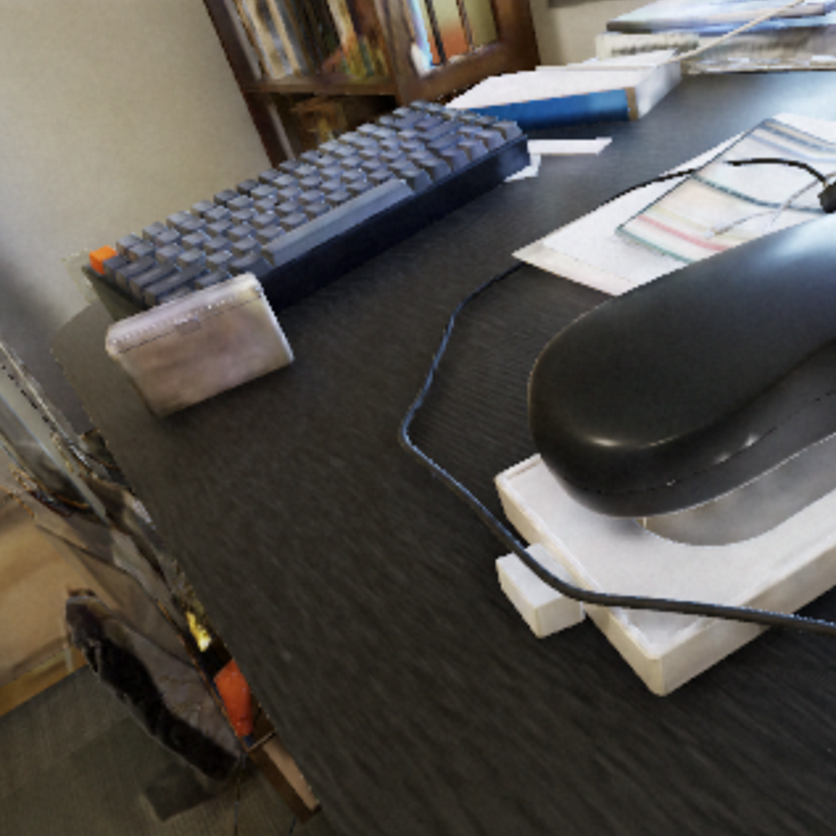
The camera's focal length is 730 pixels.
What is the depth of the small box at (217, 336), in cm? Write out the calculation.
True size ≈ 8.0 cm
Edge pixels: (124, 376), (274, 313)
Apparent size = sqrt((274 - 124)^2 + (376 - 313)^2) = 163 px
Depth = focal length * true size / apparent size = 730 * 8.0 / 163 = 35.8 cm
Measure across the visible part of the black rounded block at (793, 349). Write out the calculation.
True size ≈ 7.2 cm
Edge pixels: (742, 242), (834, 434)
Apparent size = sqrt((834 - 742)^2 + (434 - 242)^2) = 213 px
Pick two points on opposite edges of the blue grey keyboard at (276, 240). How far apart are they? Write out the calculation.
True size ≈ 31.7 cm
Edge pixels: (113, 316), (519, 127)
Apparent size = sqrt((519 - 113)^2 + (316 - 127)^2) = 448 px
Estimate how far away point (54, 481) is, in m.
1.152
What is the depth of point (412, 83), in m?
1.196
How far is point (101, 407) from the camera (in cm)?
41.5
